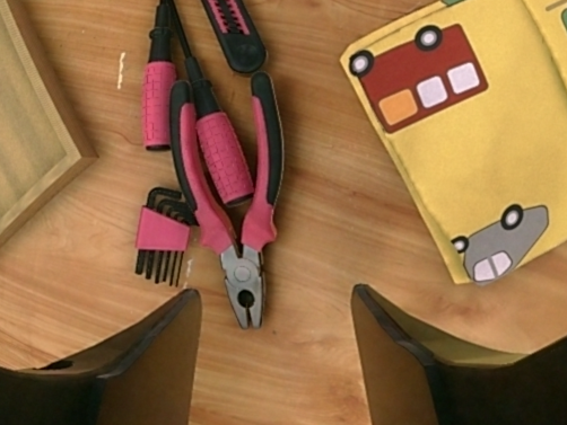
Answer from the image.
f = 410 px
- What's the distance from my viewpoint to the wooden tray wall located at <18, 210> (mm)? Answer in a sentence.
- In this image, the depth of the wooden tray wall located at <18, 210> is roughly 247mm.
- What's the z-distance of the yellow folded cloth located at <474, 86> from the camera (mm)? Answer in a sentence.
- From the lens, the yellow folded cloth located at <474, 86> is about 234mm away.
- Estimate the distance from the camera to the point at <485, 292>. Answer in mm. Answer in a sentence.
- The camera is separated from the point at <485, 292> by 256mm.
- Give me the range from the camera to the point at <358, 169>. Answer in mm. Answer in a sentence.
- The point at <358, 169> appears at a camera distance of 254mm.
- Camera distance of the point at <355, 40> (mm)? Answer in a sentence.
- In this image, the depth of the point at <355, 40> is roughly 245mm.
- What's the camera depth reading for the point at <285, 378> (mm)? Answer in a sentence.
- The point at <285, 378> is at a depth of 272mm.
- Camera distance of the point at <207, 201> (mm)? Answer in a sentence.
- The point at <207, 201> sits 242mm from the camera.
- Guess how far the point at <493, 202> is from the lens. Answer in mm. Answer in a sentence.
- The point at <493, 202> has a depth from the camera of 229mm.
